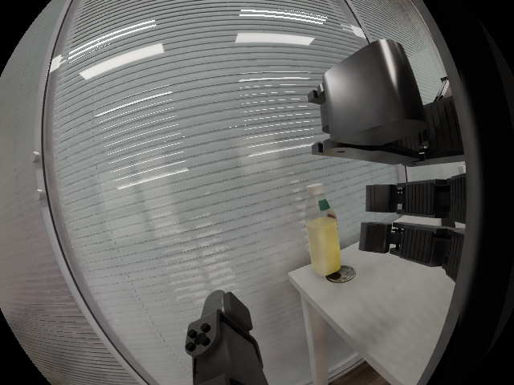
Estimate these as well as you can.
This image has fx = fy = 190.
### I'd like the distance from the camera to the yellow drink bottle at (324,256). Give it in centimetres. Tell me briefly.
Around 37.3 centimetres.

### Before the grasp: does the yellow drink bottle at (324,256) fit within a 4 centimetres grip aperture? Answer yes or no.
no

